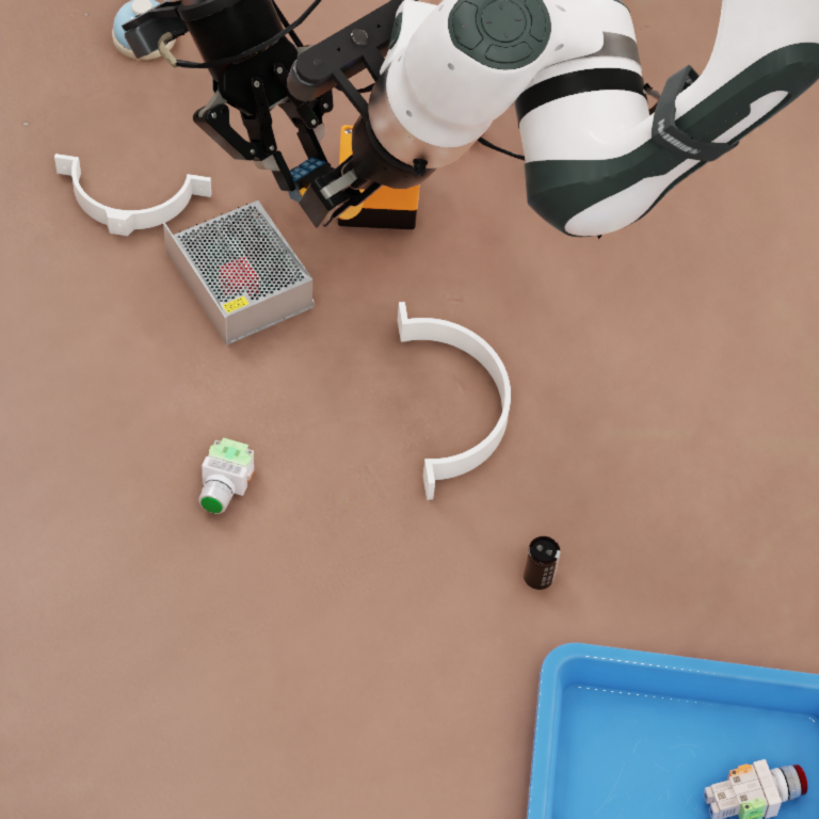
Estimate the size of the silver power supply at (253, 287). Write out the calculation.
Real size ≈ 11.8 cm
Endpoints: (209, 219), (277, 324)
Size in pixels = √((277 - 209)² + (324 - 219)²) = 125 px
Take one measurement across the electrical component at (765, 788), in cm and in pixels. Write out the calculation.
Real size ≈ 8.2 cm
Endpoints: (705, 803), (806, 778)
Size in pixels = √((806 - 705)² + (803 - 778)²) = 104 px
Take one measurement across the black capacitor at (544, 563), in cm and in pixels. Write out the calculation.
Real size ≈ 2.7 cm
Endpoints: (525, 559), (557, 566)
Size in pixels = √((557 - 525)² + (566 - 559)²) = 33 px
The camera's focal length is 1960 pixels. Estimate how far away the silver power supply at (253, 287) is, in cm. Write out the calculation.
Depth = focal length × real size / size in pixels = 1960 × 11.8 / 125 = 185.0 cm
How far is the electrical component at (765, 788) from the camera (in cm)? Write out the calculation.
Depth = focal length × real size / size in pixels = 1960 × 8.2 / 104 = 154.5 cm
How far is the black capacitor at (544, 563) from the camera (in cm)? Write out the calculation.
Depth = focal length × real size / size in pixels = 1960 × 2.7 / 33 = 160.4 cm
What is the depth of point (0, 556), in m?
1.67
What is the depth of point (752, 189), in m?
1.95
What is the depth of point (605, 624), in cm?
166.5
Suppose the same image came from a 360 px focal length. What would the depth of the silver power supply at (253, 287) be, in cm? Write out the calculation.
Depth = focal length × real size / size in pixels = 360 × 11.8 / 125 = 34.0 cm
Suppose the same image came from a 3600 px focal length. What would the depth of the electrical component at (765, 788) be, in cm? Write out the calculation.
Depth = focal length × real size / size in pixels = 3600 × 8.2 / 104 = 283.8 cm
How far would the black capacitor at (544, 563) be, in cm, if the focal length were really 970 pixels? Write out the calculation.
Depth = focal length × real size / size in pixels = 970 × 2.7 / 33 = 79.4 cm
